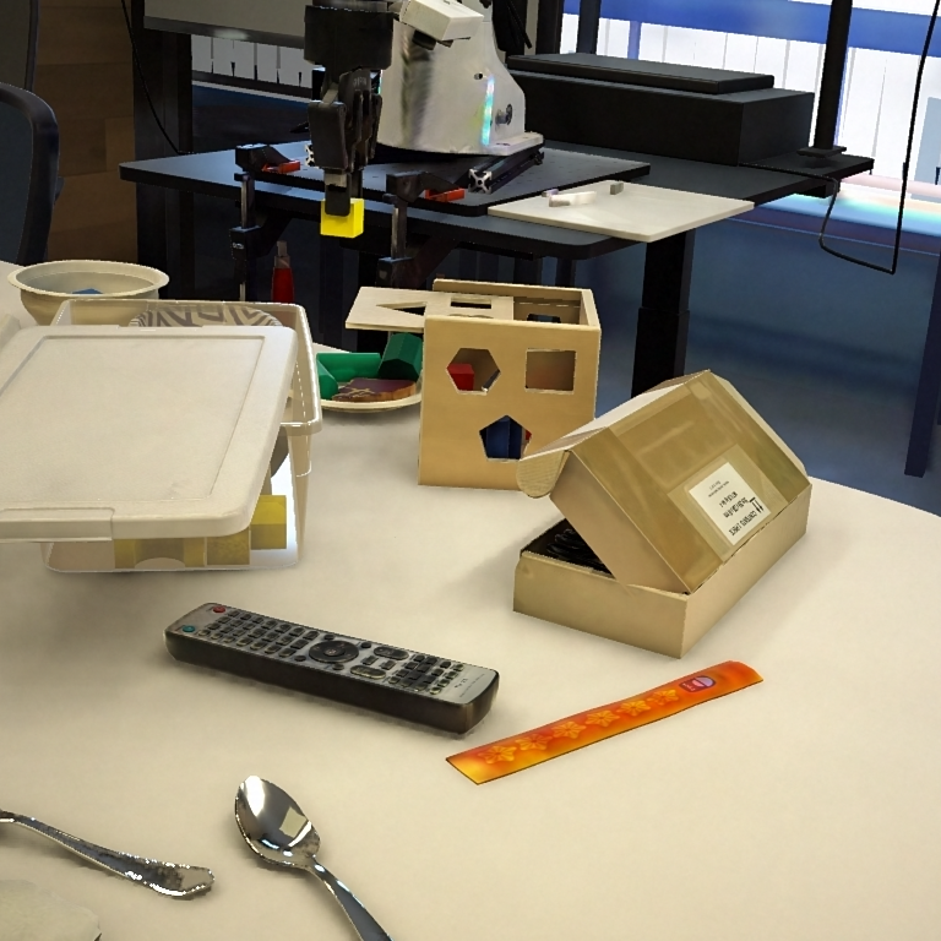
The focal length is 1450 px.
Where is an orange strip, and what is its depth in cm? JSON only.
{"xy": [646, 707], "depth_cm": 86.5}
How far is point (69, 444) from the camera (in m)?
0.88
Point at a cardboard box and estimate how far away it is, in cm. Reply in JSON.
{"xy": [674, 467], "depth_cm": 101.0}
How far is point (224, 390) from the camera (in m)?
0.98
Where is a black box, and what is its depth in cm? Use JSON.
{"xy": [563, 107], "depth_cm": 214.0}
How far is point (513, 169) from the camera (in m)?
1.71
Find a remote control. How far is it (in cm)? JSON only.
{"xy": [279, 662], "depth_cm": 84.3}
